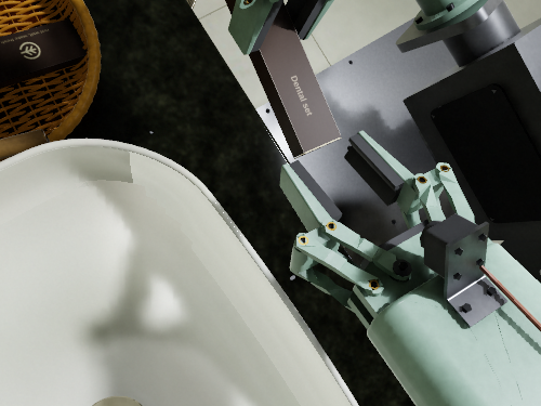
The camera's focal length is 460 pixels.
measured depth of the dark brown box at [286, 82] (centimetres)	31
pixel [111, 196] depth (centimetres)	40
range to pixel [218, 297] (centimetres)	43
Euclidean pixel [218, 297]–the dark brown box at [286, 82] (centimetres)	22
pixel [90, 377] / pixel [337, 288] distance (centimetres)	26
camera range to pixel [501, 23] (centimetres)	62
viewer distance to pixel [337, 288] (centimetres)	28
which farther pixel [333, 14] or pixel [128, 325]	pixel [333, 14]
